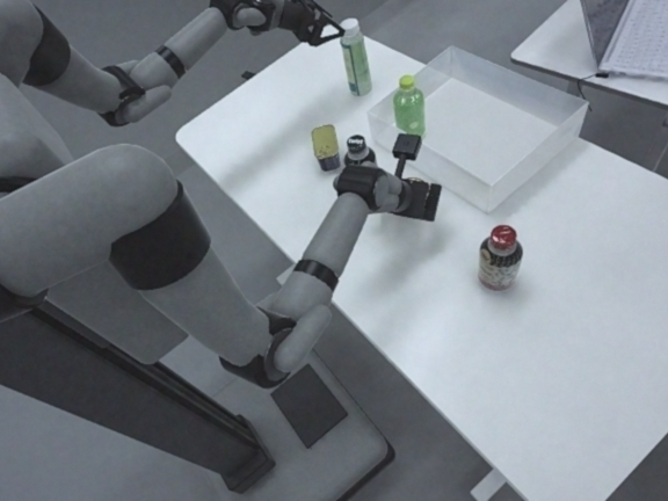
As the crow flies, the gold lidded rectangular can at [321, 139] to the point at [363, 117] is 14.6 cm.
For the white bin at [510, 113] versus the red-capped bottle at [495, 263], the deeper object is the white bin.
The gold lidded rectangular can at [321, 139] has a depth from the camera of 105.6 cm.
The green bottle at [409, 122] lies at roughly 99.4 cm from the camera.
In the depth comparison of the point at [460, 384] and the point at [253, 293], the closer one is the point at [460, 384].
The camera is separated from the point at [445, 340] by 79.8 cm.
